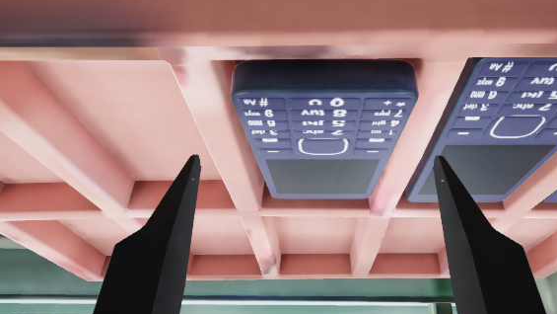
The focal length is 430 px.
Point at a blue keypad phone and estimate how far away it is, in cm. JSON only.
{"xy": [349, 110], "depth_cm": 13.1}
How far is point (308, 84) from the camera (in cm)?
12.2
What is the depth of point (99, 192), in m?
0.22
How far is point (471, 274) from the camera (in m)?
0.10
